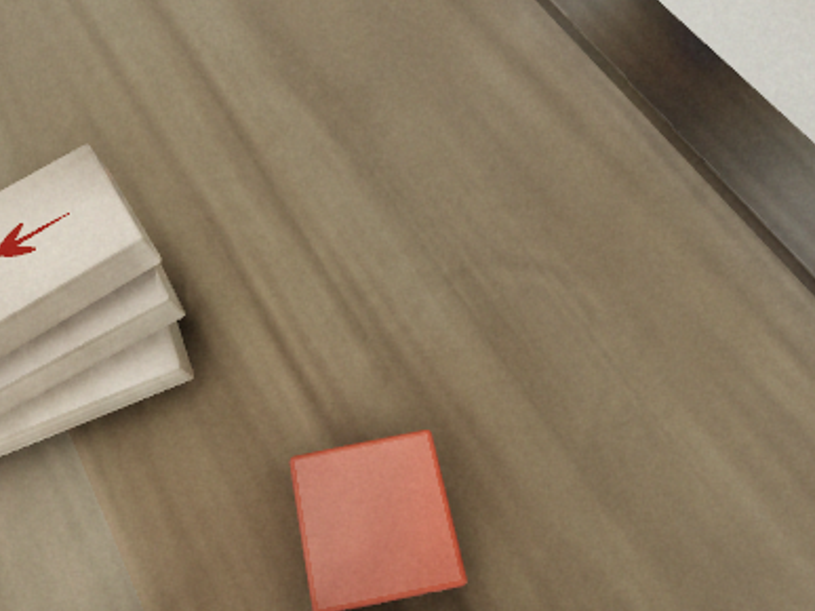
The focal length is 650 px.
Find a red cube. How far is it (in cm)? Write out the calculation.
Position in the image: (394, 531)
Opposite edges: (301, 537), (448, 506)
Size in the image = √((448 - 301)² + (537 - 506)²) = 150 px
Real size ≈ 2.9 cm
Depth = focal length · real size / size in the image = 650 · 2.9 / 150 = 12.6 cm
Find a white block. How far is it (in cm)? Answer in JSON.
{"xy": [41, 268], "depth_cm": 13.1}
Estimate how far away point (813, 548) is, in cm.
14.3
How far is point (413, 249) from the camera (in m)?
0.174
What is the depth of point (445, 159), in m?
0.184
